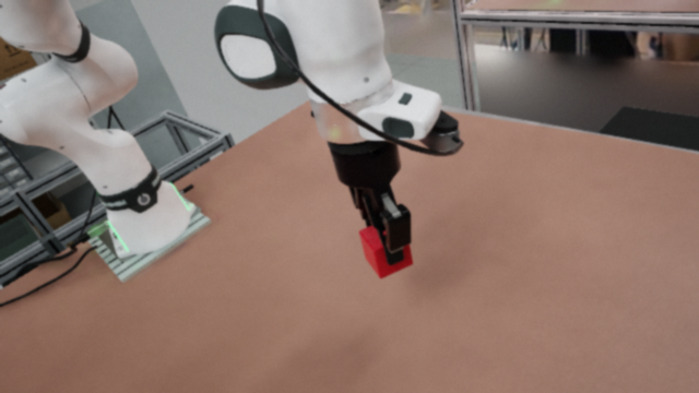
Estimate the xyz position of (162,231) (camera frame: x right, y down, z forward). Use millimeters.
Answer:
(-381, 72, 972)

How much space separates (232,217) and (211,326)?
0.979 ft

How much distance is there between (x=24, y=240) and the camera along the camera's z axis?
1.51m

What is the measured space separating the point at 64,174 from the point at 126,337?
4.044 feet

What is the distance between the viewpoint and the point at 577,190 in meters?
0.82

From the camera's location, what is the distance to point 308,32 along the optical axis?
42.5cm

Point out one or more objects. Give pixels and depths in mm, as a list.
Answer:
- red block [382, 270]: 601 mm

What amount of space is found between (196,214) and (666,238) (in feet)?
2.87

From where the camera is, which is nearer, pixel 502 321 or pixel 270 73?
pixel 270 73

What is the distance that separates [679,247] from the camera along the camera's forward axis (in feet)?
2.20

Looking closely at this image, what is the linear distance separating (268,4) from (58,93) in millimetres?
536

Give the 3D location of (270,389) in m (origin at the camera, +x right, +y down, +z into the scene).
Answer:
(-0.108, 0.263, 0.652)

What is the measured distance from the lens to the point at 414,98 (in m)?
0.48

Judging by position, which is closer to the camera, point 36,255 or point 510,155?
point 510,155

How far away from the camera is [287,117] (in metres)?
1.38

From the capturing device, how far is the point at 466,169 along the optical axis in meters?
0.95

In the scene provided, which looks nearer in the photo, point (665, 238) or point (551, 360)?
point (551, 360)

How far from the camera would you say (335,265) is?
81.9cm
